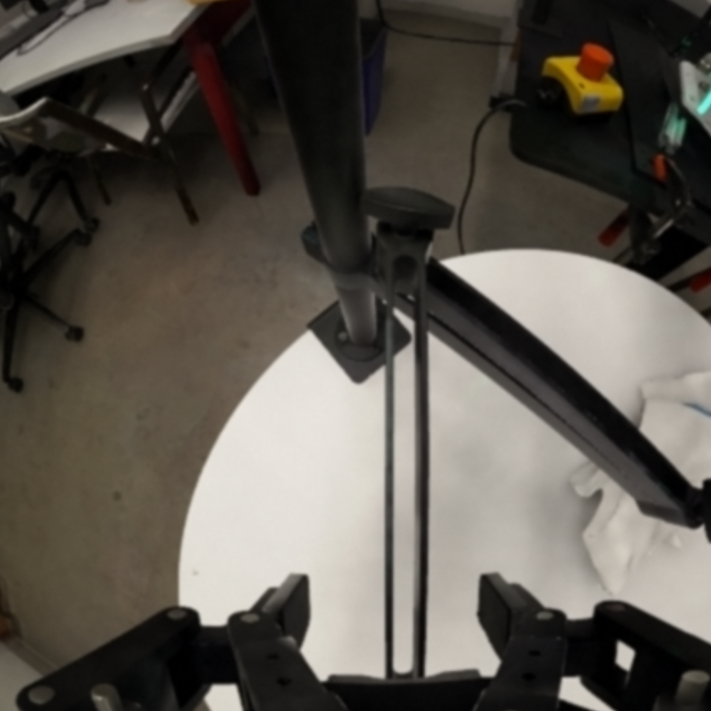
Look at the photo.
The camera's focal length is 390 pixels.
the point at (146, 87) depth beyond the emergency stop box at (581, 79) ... 457 millimeters.
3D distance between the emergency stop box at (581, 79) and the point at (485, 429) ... 423 millimeters.
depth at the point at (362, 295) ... 266 millimeters.
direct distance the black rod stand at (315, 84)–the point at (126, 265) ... 1465 millimeters.
